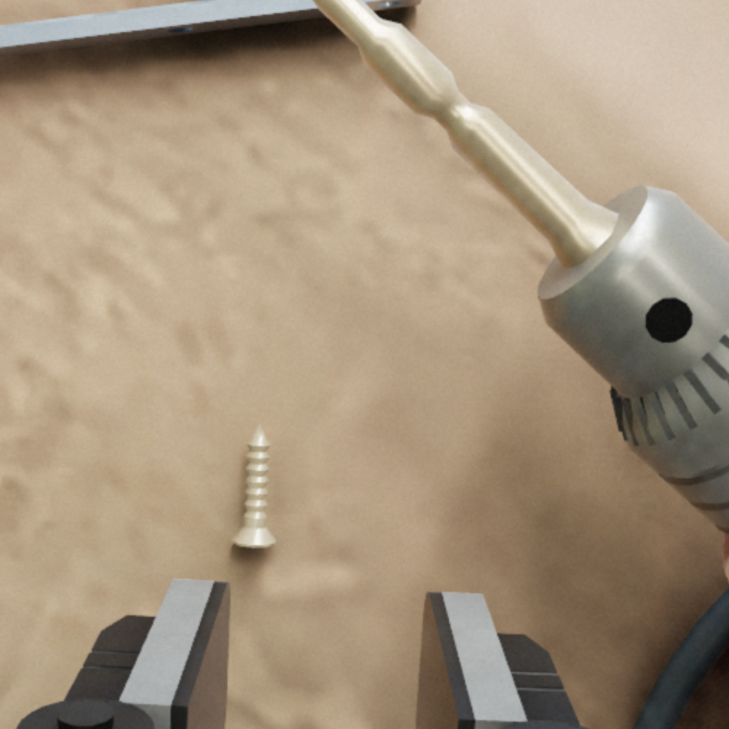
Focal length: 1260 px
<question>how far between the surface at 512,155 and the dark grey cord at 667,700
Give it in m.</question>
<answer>0.101 m</answer>
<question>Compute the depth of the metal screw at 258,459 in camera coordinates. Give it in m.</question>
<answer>0.195 m</answer>
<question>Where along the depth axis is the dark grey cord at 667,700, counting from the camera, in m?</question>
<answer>0.202 m</answer>
